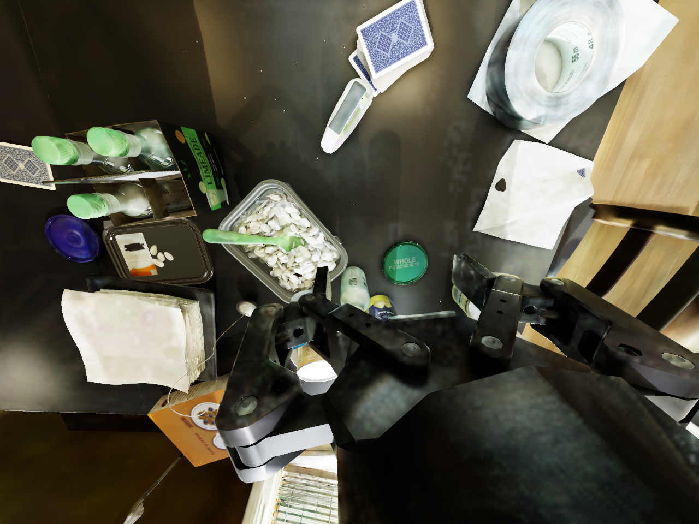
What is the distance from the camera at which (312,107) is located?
362 mm

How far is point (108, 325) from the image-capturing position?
1.276 feet

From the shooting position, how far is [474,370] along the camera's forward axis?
7.2 cm

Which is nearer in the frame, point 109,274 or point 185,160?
point 185,160

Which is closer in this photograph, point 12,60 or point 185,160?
point 185,160

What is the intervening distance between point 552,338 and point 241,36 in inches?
19.15

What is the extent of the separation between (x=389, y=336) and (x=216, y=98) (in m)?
0.445

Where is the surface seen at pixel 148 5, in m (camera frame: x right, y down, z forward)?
(-0.273, -0.348, 0.316)

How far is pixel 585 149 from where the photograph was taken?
1.286 ft

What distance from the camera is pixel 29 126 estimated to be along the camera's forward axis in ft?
1.187

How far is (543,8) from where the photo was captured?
289 mm

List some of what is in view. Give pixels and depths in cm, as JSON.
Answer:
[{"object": "white napkin", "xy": [543, 191], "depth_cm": 40.7}, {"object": "plastic container", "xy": [242, 208], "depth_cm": 35.4}]

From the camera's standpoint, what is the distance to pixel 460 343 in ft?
0.271

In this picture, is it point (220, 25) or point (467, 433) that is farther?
point (220, 25)

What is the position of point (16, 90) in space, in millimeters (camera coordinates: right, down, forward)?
(-494, -255, 345)

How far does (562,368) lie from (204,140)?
45.4cm

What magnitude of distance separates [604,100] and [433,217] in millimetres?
309

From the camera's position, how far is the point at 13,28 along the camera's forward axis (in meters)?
0.321
